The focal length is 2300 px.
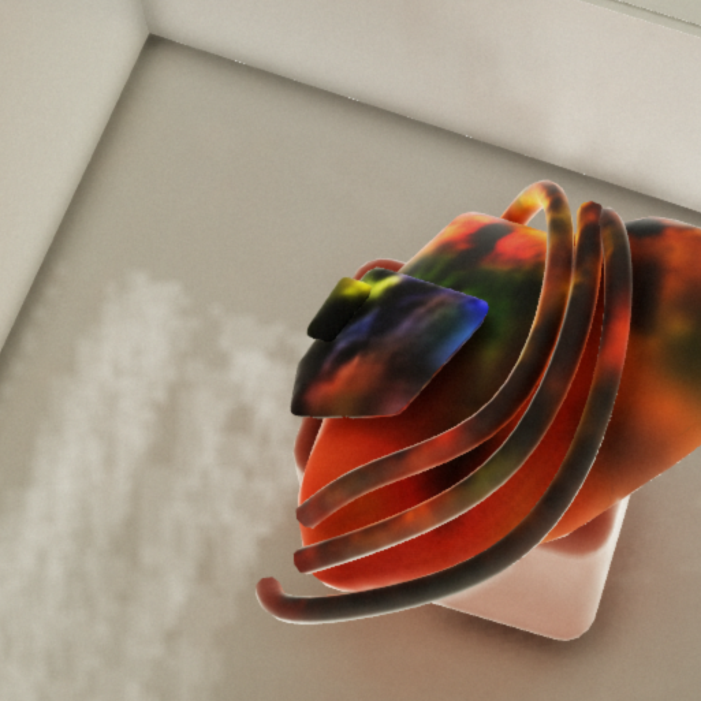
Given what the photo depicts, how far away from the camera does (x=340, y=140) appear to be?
24.76 inches

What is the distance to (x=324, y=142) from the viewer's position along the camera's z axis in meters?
0.629

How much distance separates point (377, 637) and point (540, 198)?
0.138 metres

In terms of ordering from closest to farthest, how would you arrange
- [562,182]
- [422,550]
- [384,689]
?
1. [422,550]
2. [384,689]
3. [562,182]

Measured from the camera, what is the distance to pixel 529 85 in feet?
1.932

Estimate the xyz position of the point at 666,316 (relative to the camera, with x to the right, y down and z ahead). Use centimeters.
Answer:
(6.4, -0.7, 46.7)

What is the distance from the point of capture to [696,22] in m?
0.292

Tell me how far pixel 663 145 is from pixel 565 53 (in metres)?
0.041

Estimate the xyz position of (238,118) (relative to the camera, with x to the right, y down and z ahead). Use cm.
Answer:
(-3.1, -6.4, 63.3)

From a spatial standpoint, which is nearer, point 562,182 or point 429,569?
point 429,569

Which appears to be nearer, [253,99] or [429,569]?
[429,569]

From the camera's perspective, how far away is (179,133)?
0.632 metres

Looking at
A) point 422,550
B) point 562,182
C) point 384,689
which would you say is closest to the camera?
point 422,550

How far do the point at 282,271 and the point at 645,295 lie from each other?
0.165 m

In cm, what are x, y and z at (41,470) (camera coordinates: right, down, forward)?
(-8.0, 3.1, 59.7)

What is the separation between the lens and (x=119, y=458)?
597 mm

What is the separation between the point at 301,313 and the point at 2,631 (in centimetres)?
11.4

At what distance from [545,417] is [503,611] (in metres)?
0.114

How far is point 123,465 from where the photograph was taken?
0.596 m

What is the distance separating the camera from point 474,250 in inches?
19.66

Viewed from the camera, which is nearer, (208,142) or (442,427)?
(442,427)

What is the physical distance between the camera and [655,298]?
0.470 m

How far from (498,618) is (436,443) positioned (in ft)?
0.376
